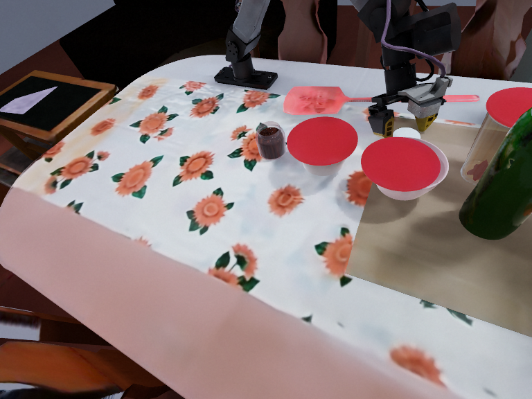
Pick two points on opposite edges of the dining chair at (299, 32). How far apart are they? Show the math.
Physical size ≈ 13.1 cm
Opposite edges: (281, 32), (323, 32)
Size in the image = 323 - 281 = 42 px
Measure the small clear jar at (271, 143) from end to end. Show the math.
Physical size ≈ 8.7 cm
Opposite edges: (267, 121), (274, 159)
Size in the image = √((274 - 267)² + (159 - 121)²) = 39 px
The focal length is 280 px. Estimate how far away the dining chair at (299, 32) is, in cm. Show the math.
Depth = focal length × physical size / size in the image = 280 × 13.1 / 42 = 87.3 cm
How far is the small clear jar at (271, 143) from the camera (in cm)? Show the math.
Depth = focal length × physical size / size in the image = 280 × 8.7 / 39 = 62.5 cm
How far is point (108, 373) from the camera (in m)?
0.482
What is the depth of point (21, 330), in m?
0.523
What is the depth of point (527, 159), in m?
0.324
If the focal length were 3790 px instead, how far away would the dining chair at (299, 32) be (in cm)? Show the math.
Depth = focal length × physical size / size in the image = 3790 × 13.1 / 42 = 1182.1 cm
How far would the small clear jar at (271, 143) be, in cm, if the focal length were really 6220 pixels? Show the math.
Depth = focal length × physical size / size in the image = 6220 × 8.7 / 39 = 1387.5 cm
